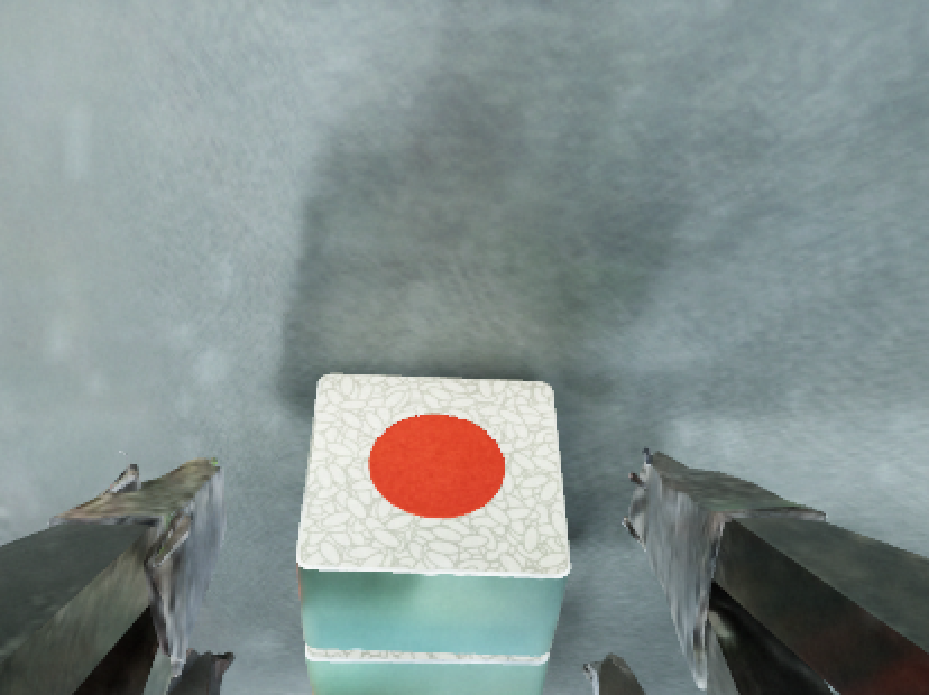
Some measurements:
How far must the jaws travel forward to reach the level of the point at (93, 355)?
Answer:
16 mm
How far must you still advance to be level with the point at (674, 301)?
Answer:
10 mm
Estimate the distance from the camera to the point at (568, 375).
Answer:
156 mm
Relative to where the hand is now, is the point at (568, 375) left or right?
Answer:
Right
Does reaching the point at (93, 355) mean moving the hand left or right?
Answer:
Left
